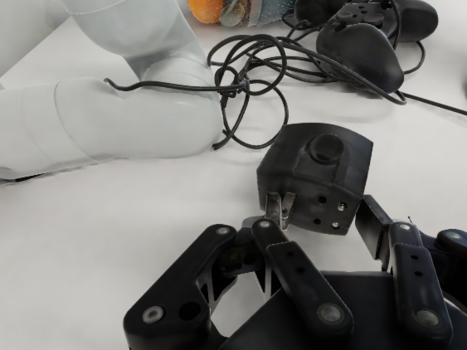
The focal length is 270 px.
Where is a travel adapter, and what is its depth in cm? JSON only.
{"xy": [310, 160], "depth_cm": 15.4}
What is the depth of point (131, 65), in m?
0.251
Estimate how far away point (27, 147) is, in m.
0.224
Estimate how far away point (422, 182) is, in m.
0.227
